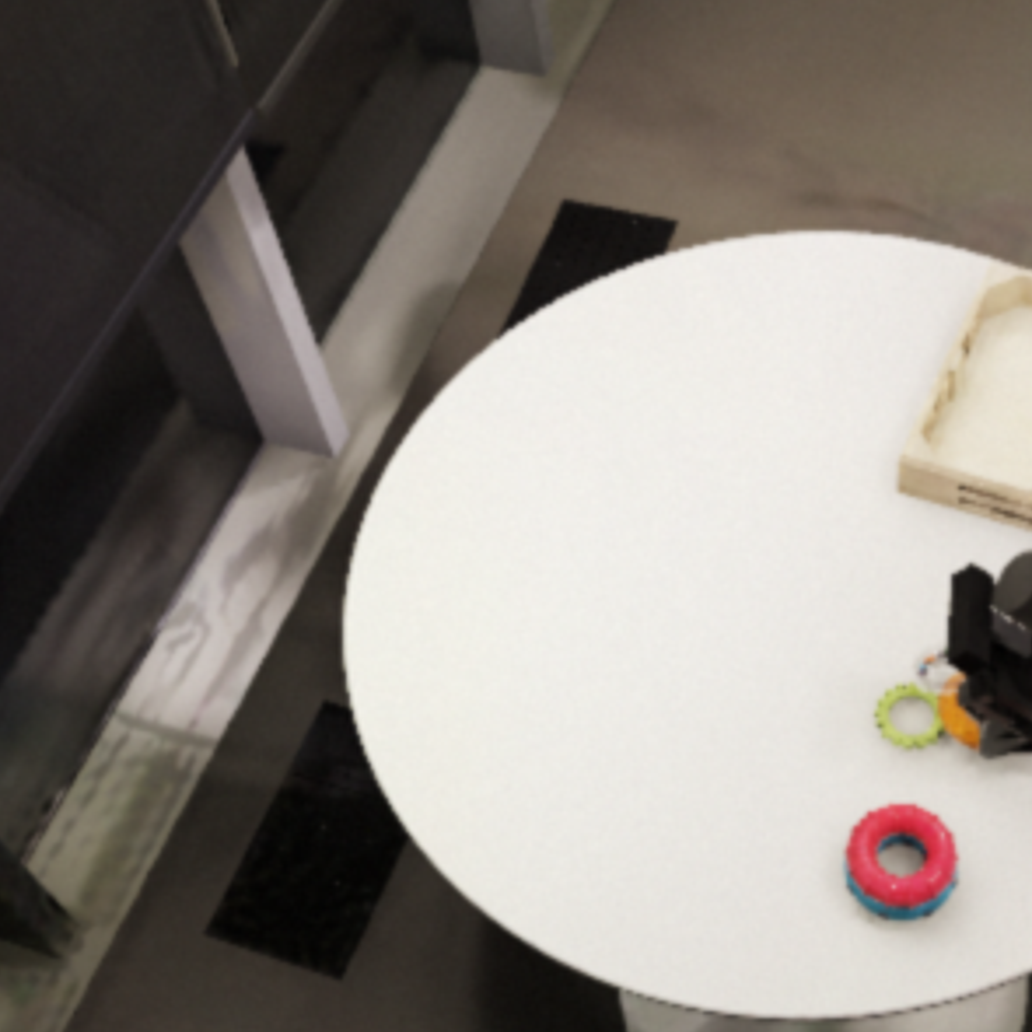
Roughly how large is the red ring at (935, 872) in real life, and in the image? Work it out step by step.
Physical size ≈ 9.1 cm
Edge pixels: (864, 818), (940, 895)
Size in the image = √((940 - 864)² + (895 - 818)²) = 108 px
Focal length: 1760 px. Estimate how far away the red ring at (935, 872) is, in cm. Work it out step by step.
Depth = focal length × physical size / size in the image = 1760 × 9.1 / 108 = 148.3 cm
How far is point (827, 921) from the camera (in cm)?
153.2
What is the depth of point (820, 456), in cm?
181.0
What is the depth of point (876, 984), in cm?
149.5
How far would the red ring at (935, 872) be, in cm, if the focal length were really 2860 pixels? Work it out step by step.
Depth = focal length × physical size / size in the image = 2860 × 9.1 / 108 = 241.0 cm
